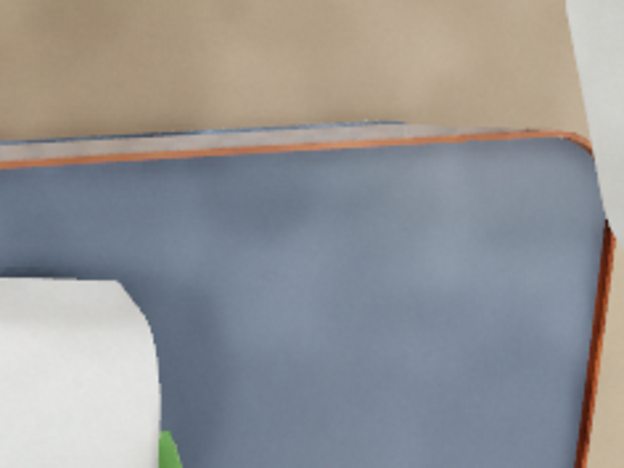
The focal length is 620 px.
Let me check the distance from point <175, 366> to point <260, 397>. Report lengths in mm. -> about 31 mm
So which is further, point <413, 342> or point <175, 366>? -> point <413, 342>
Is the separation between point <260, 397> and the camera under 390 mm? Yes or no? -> yes
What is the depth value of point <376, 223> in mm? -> about 216 mm
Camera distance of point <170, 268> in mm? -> about 189 mm
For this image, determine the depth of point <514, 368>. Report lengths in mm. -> about 246 mm
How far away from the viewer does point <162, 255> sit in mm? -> about 187 mm
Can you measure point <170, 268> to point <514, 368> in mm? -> about 128 mm
